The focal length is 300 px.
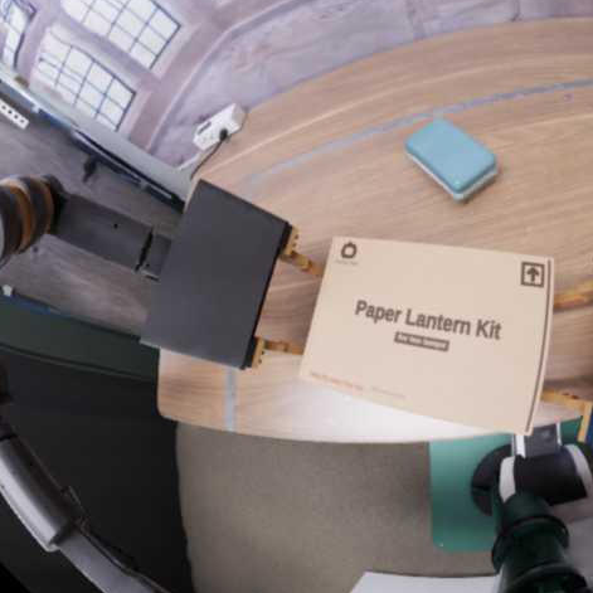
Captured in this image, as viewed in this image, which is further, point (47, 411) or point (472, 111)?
point (47, 411)

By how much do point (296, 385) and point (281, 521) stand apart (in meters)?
1.299

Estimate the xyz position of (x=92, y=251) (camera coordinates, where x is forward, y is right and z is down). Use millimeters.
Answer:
(203, -164, -32)

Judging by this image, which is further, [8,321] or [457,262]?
[8,321]

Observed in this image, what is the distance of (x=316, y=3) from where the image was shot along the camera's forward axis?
1.271ft

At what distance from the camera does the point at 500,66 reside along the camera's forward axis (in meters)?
0.333

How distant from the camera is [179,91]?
2.006 ft

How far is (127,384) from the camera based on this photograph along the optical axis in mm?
1536

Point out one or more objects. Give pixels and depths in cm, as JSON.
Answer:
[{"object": "brown cardboard package", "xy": [450, 307], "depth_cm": 21.2}, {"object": "white power strip", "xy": [234, 120], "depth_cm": 64.1}, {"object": "blue case", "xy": [462, 152], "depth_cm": 29.9}]

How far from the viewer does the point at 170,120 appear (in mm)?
695

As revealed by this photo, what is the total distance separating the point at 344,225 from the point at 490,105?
31.4 cm

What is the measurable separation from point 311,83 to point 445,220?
495mm

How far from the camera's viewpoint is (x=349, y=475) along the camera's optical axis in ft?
3.693

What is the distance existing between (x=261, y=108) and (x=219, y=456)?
5.429 ft

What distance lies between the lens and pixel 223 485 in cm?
145.6

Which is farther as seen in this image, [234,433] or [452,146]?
[234,433]

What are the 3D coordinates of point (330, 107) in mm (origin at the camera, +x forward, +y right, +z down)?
(518, 59, -375)

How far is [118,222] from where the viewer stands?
0.205m
